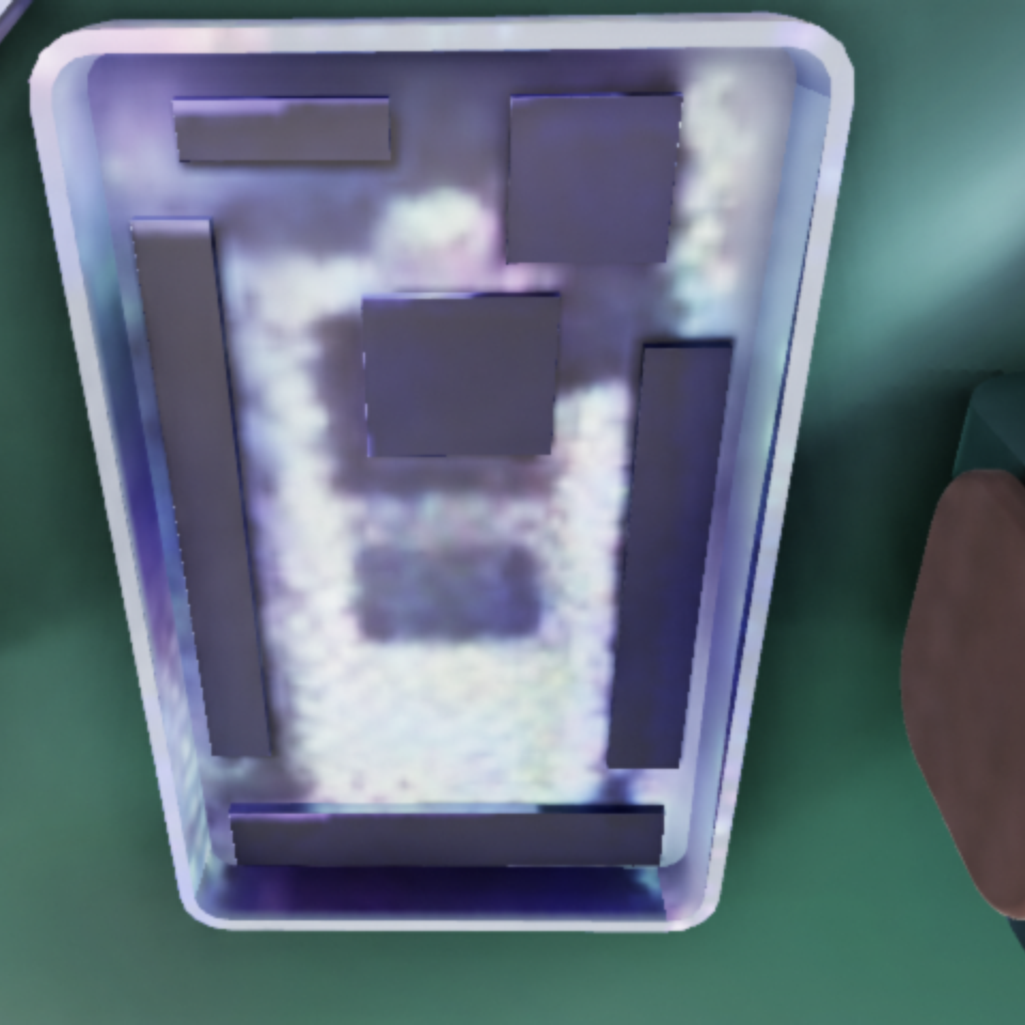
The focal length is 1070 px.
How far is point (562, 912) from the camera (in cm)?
13.0
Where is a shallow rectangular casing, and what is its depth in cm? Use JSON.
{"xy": [539, 633], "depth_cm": 11.7}
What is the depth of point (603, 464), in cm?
10.8
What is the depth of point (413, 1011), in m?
0.152
